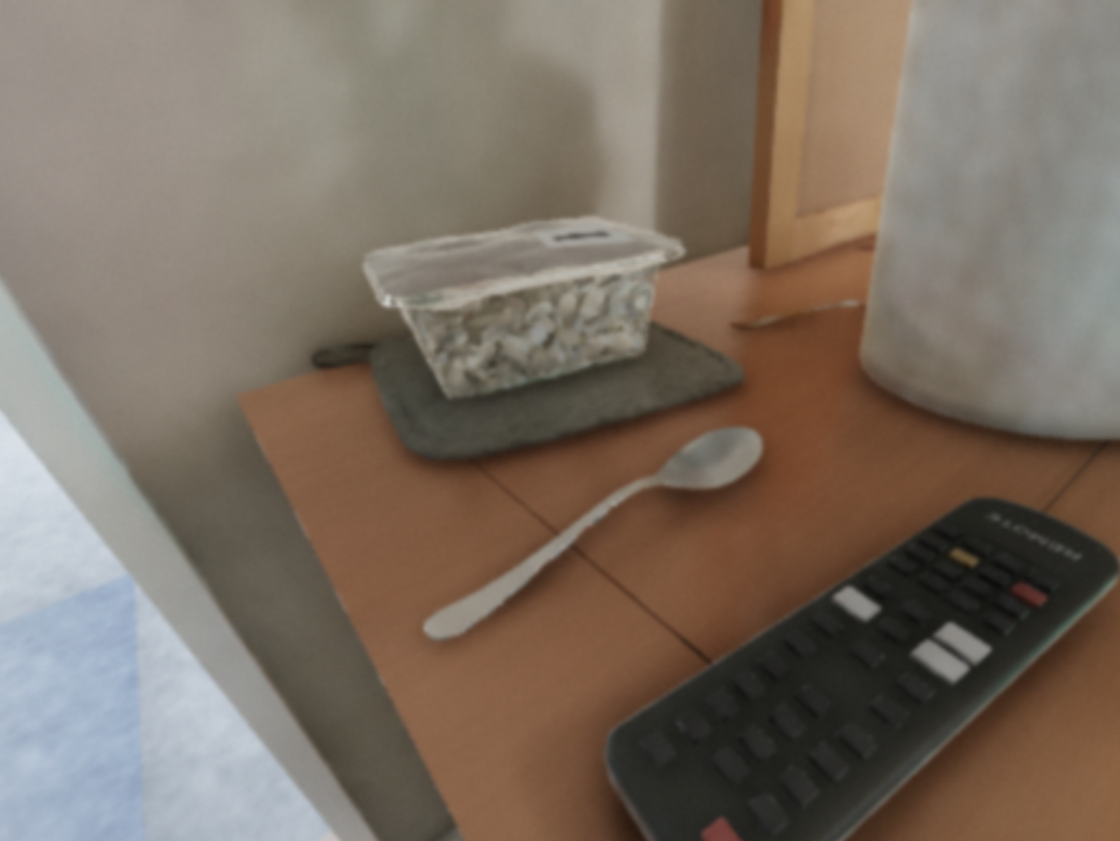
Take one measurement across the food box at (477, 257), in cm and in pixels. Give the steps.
Real size ≈ 17.6 cm
Edge pixels: (373, 276), (644, 229)
Apparent size = √((644 - 373)² + (276 - 229)²) = 275 px
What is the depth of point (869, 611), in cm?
14.7
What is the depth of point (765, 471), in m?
0.24
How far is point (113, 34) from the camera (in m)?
0.28
